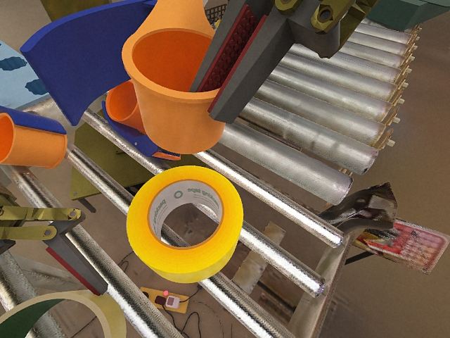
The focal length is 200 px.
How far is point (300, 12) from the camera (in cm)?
9.2
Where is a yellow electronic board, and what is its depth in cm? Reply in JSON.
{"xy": [159, 296], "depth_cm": 75.9}
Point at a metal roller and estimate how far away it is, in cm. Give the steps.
Location: (256, 316)
Edges: (238, 319), (254, 301)
Size in the image = √((254 - 238)² + (319 - 301)²) = 24 px
True size ≈ 2.4 cm
Depth = focal length × true size / size in the image = 200 × 2.4 / 24 = 20.0 cm
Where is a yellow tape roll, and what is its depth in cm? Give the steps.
Location: (148, 225)
Edges: (149, 266), (224, 176)
Size in the image = √((224 - 149)² + (266 - 176)²) = 117 px
True size ≈ 11.8 cm
Depth = focal length × true size / size in the image = 200 × 11.8 / 117 = 20.2 cm
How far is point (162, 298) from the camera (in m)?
0.757
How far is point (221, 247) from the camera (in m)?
0.195
